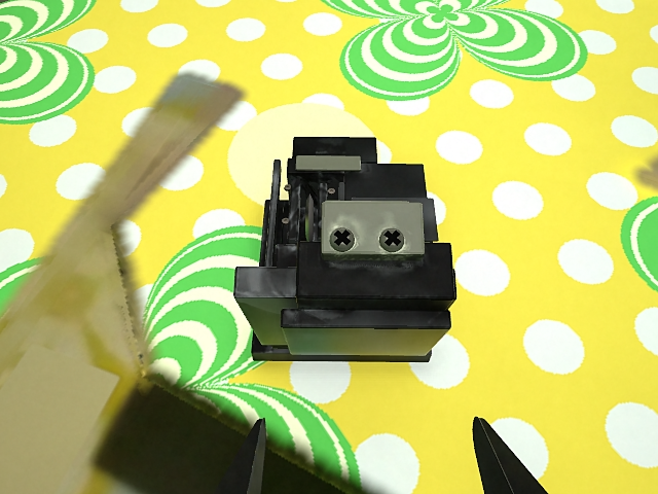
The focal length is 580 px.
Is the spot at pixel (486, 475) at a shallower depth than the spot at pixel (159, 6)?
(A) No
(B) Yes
B
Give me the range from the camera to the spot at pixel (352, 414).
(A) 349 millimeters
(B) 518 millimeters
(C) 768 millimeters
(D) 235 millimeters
D
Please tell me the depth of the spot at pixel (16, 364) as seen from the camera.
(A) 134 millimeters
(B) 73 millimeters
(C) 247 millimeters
C
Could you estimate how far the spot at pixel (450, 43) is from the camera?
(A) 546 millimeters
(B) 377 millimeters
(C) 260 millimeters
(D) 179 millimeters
B
